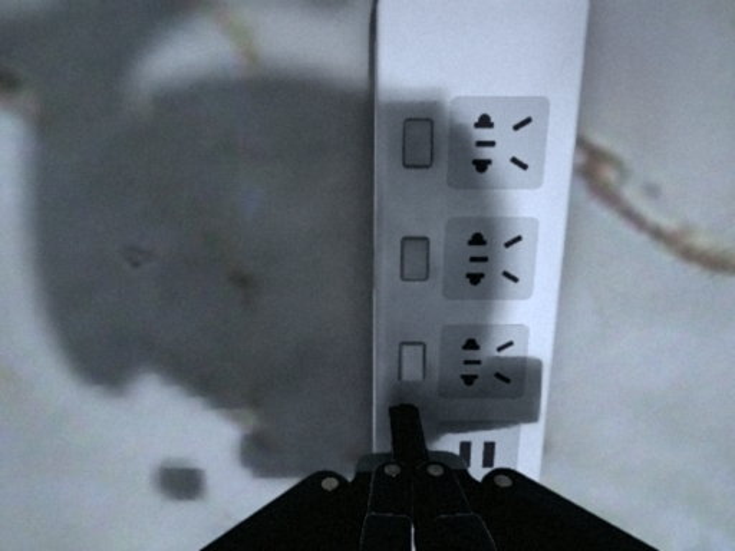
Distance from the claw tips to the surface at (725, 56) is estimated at 199 millimeters.
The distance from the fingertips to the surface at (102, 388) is 146 millimeters.
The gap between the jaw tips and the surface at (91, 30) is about 202 millimeters.
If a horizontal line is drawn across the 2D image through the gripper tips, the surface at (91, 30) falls above it.
